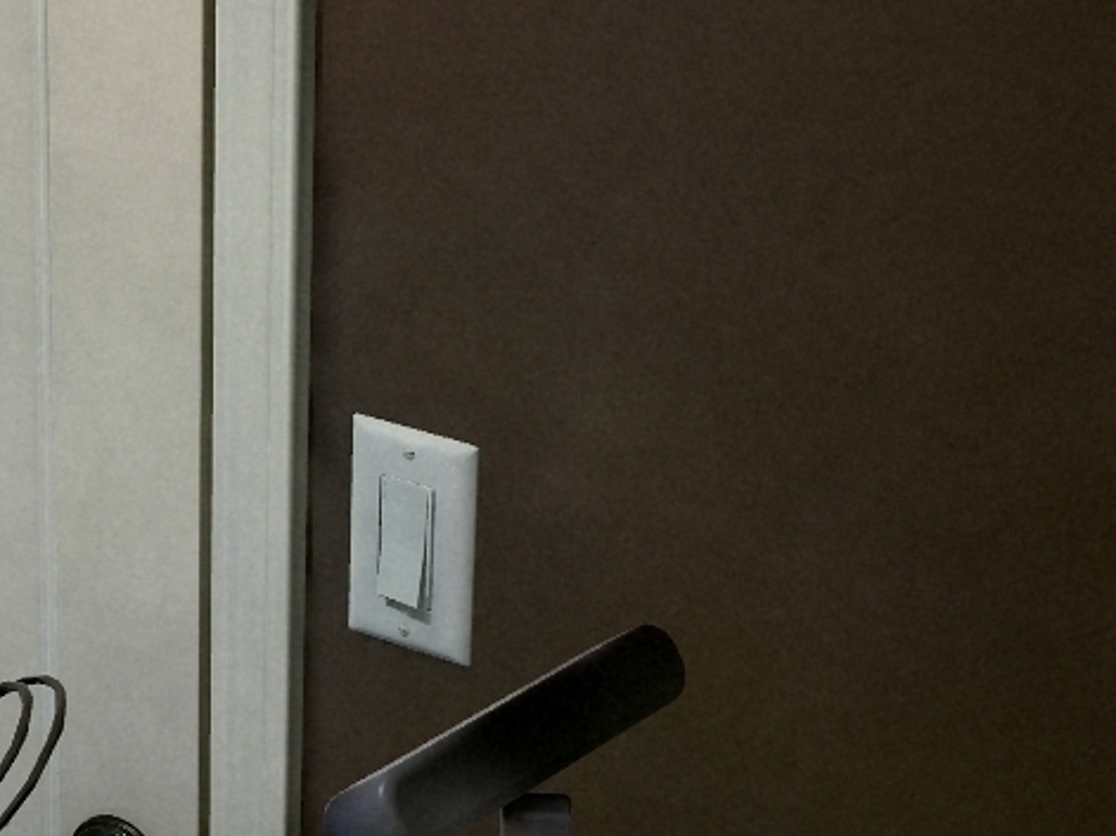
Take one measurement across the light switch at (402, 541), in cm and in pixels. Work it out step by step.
True span ≈ 6.1 cm
Opposite edges: (401, 603), (404, 485)
Span in pixels = sqrt((404 - 401)^2 + (603 - 485)^2) = 118 px
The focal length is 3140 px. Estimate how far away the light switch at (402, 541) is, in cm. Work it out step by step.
Distance from the camera = focal length * true span / span in pixels = 3140 * 6.1 / 118 = 162.3 cm
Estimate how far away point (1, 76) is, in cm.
167.3
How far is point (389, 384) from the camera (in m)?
1.56
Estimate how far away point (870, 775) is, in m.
1.45
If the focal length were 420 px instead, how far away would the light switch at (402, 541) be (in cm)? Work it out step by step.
Distance from the camera = focal length * true span / span in pixels = 420 * 6.1 / 118 = 21.7 cm
